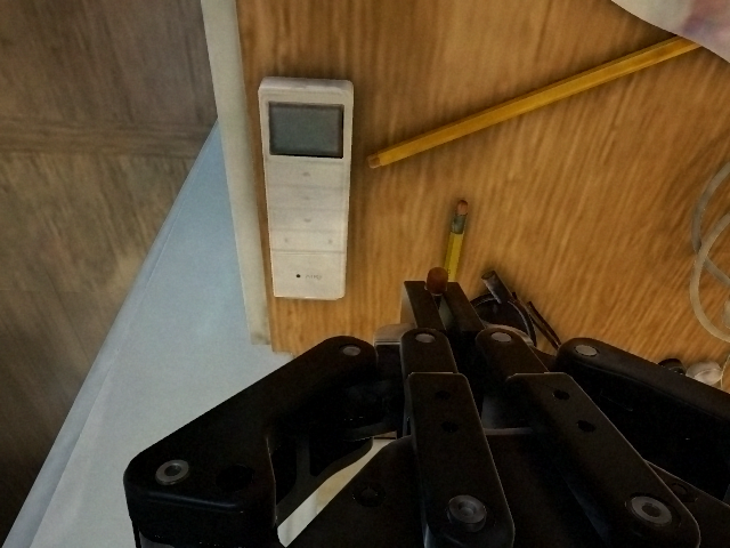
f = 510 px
Using depth, how far is the spot at (x=195, y=243) from the tangled cables at (x=697, y=267)?
=> distance from the spot at (x=195, y=243) to the tangled cables at (x=697, y=267) is roughly 38.0cm
Need to know if the spot at (x=720, y=200) is further from the camera than the yellow pencil at (x=473, y=121). Answer yes or no.
=> Yes.
How far off is the tangled cables at (x=697, y=267) from whoever took this picture?
=> The tangled cables at (x=697, y=267) lie at roughly 26.7cm from the camera.
how much farther is the spot at (x=552, y=295) compared to the white remote control at (x=315, y=143)
=> The depth offset of the spot at (x=552, y=295) relative to the white remote control at (x=315, y=143) is 9.1cm.
